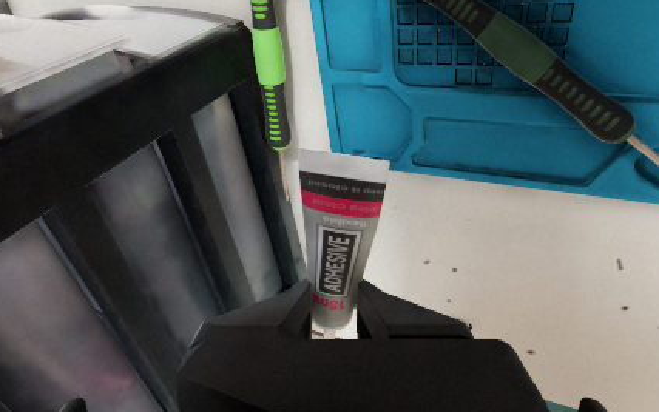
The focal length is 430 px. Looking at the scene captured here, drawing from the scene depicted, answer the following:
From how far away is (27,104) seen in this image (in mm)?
134

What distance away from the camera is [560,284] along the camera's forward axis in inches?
8.53

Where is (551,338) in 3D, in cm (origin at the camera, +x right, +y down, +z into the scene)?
(12.3, 7.3, 24.1)

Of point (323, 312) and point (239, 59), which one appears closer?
point (323, 312)

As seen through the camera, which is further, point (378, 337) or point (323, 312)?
point (323, 312)

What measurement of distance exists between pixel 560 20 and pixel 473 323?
0.175 meters

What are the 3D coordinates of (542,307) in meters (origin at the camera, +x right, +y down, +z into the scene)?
(0.113, 0.054, 0.231)

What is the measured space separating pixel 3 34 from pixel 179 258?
0.109 m

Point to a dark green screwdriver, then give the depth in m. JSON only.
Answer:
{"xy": [545, 67], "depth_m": 0.146}

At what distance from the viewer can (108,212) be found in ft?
0.547

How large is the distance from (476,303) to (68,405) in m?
0.215

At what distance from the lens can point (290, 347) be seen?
0.301ft

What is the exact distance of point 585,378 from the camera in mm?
248

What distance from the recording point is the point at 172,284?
20.3cm

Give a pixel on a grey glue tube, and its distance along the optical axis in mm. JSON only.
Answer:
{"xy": [331, 235], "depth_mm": 144}

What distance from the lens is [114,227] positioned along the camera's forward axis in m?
0.170

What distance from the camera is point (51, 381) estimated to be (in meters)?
0.157

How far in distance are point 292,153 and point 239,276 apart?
7.2 centimetres
